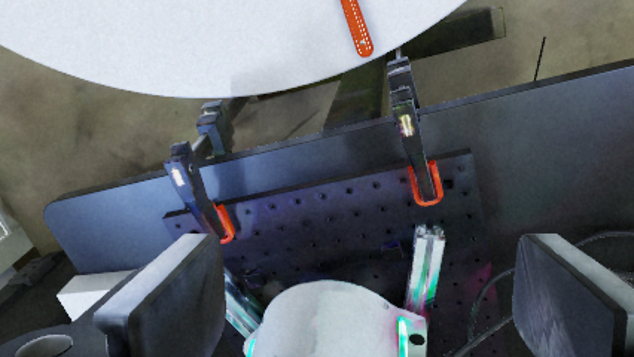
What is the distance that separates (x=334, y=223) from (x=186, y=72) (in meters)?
0.246

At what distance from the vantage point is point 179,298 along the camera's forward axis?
0.241 feet

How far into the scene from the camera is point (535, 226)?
16.60 inches

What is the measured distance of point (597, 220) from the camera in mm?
409

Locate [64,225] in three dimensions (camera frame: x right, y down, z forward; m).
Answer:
(-0.265, 0.050, 0.508)

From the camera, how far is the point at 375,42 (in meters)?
0.479

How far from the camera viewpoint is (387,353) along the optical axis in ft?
1.262

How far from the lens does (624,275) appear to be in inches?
14.42

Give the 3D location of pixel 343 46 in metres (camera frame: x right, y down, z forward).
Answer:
(0.029, -0.139, 0.487)

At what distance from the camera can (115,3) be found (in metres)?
0.507

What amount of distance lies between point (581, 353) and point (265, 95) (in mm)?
1209

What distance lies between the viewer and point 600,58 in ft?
3.648

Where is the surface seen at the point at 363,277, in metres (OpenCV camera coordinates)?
(0.050, 0.101, 0.464)

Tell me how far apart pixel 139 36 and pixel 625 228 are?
533 millimetres

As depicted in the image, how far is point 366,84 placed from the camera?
0.825 metres
